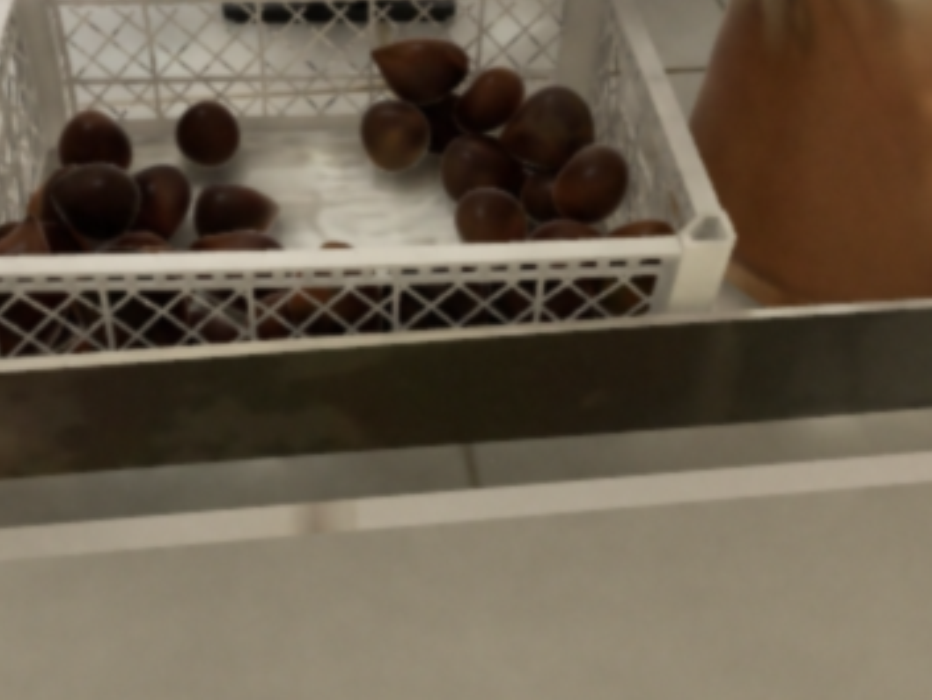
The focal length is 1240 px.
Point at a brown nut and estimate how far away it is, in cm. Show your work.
Location: (88, 188)
Edge pixels: (70, 172), (127, 229)
Apparent size = sqrt((127 - 70)**2 + (229 - 172)**2) = 81 px
Physical size ~ 5.0 cm
Distance = focal length * physical size / apparent size = 1240 * 5.0 / 81 = 76.5 cm
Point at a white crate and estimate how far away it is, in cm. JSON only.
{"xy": [349, 186], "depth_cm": 87.6}
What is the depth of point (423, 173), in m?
0.888
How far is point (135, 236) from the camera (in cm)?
76.4
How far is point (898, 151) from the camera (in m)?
0.698
